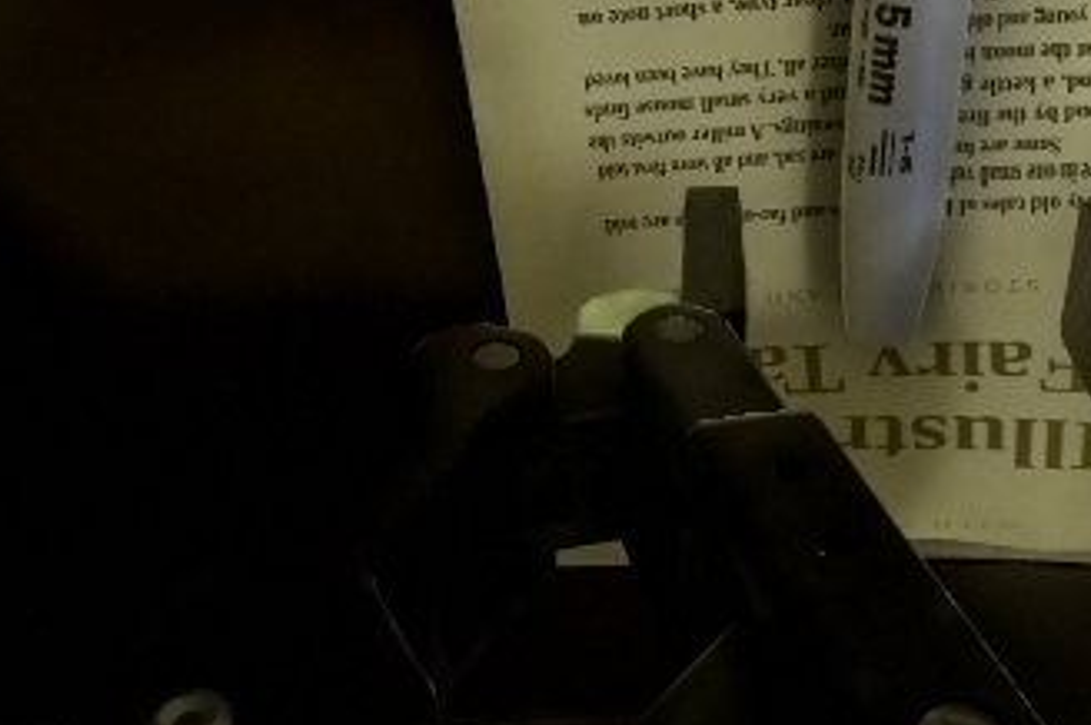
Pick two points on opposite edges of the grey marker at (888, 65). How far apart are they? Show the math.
Real size ~ 1.6 cm
Edge pixels: (848, 62), (960, 71)
Size in the image = sqrt((960 - 848)**2 + (71 - 62)**2) = 112 px
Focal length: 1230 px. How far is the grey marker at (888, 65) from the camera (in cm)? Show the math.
Distance from the camera = focal length * real size / size in the image = 1230 * 1.6 / 112 = 17.6 cm
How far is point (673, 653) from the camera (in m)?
0.116
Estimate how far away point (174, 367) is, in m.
0.253
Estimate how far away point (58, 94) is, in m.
0.232
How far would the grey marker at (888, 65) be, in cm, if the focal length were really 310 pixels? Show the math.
Distance from the camera = focal length * real size / size in the image = 310 * 1.6 / 112 = 4.4 cm
